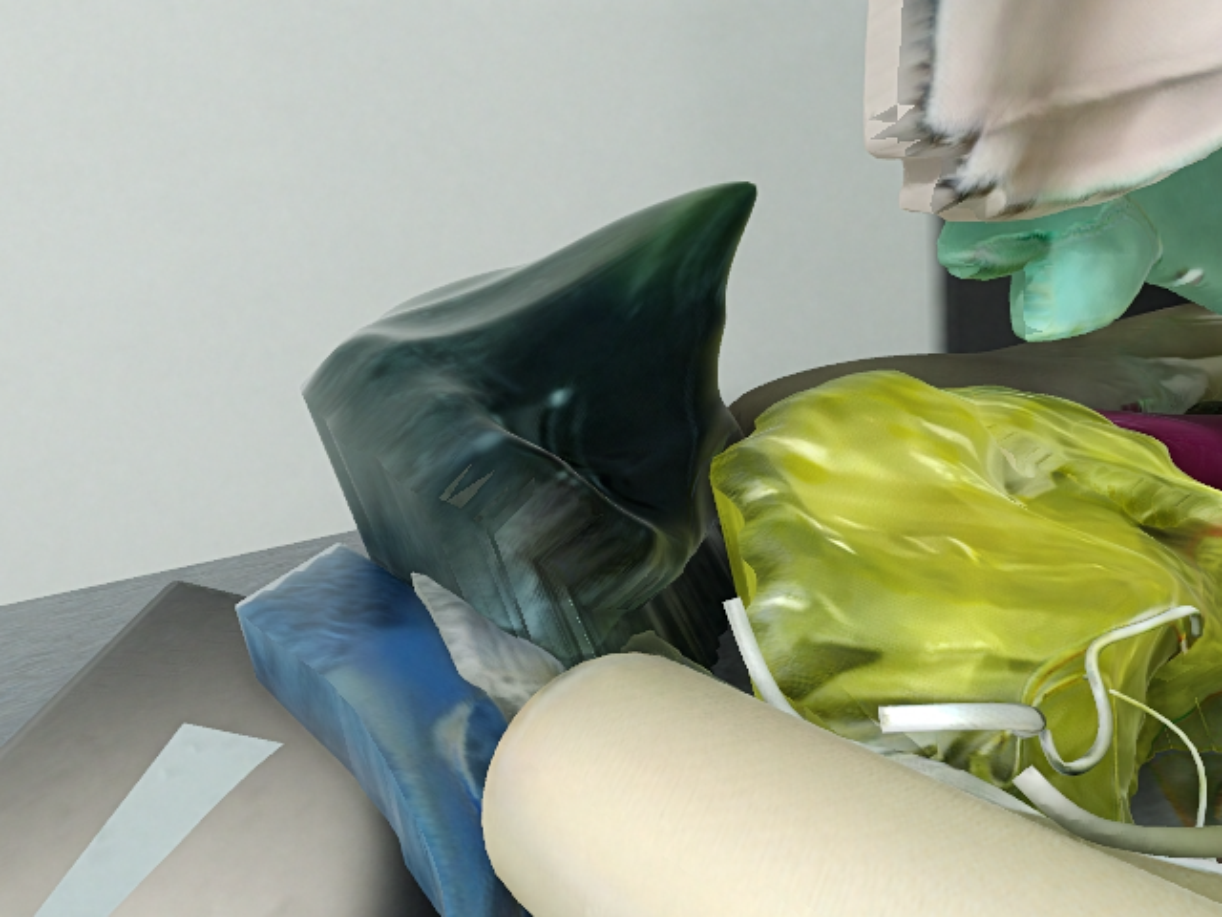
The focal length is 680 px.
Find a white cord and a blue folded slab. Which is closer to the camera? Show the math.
White cord: pixel (1037, 791), depth: about 13.2 cm
Blue folded slab: pixel (384, 675), depth: about 19.5 cm
Compare the depths: 13.2 < 19.5
Closer to the camera: white cord
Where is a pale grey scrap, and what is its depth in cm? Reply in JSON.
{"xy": [130, 835], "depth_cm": 18.2}
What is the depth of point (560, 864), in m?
0.127
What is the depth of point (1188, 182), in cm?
25.5
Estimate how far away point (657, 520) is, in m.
0.243
